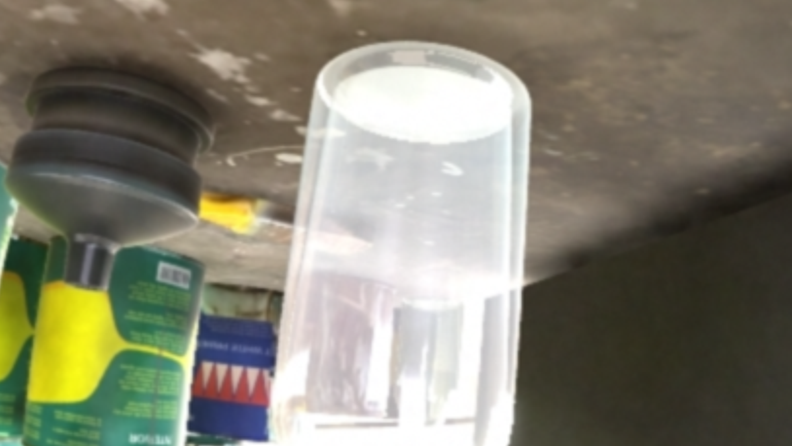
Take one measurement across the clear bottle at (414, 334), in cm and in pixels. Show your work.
Actual span ≈ 6.4 cm
Edge pixels: (280, 324), (517, 342)
Span in pixels = √((517 - 280)² + (342 - 324)²) = 238 px
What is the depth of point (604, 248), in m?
0.429
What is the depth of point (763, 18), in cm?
15.9
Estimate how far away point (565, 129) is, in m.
0.251
